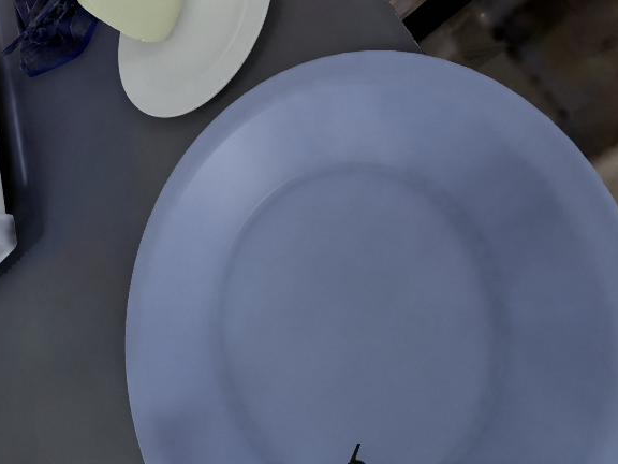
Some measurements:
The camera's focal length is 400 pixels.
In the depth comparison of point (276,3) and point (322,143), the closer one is point (322,143).
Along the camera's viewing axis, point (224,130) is 23.7 cm out.
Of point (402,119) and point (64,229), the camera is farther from point (64,229).
